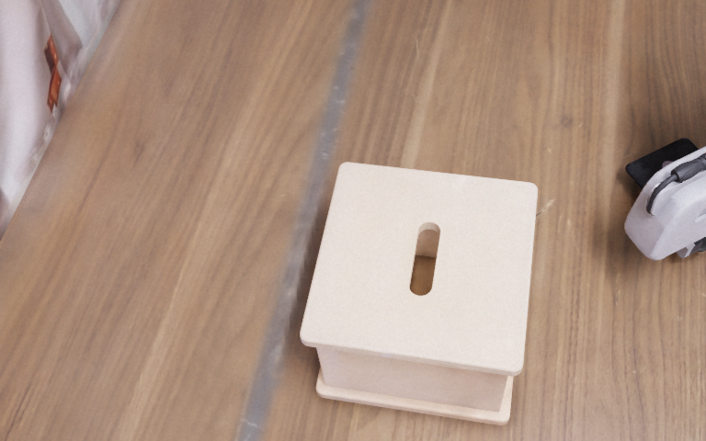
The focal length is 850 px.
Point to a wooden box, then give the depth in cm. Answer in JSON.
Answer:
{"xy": [398, 333], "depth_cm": 56.2}

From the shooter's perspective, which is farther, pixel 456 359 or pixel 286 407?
pixel 286 407

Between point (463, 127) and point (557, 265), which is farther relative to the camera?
point (463, 127)

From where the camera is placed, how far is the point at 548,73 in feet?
2.694

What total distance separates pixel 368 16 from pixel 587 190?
298 mm

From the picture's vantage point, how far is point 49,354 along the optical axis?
2.274 ft

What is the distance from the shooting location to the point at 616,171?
75.4 cm

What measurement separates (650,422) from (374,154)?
329 millimetres

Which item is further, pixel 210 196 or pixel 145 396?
pixel 210 196

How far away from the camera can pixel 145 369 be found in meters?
0.680

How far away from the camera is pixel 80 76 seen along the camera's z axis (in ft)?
2.891

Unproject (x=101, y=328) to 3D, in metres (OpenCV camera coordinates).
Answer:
(-0.209, 0.090, 0.703)

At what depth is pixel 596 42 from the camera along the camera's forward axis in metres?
0.838

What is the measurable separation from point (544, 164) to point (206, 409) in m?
0.364

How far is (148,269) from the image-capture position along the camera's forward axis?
2.397 ft

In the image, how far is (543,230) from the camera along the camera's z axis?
0.726 metres

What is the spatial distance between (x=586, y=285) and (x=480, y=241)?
0.148 metres

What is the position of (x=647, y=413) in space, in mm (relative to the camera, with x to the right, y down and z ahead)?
(221, 145, 635)
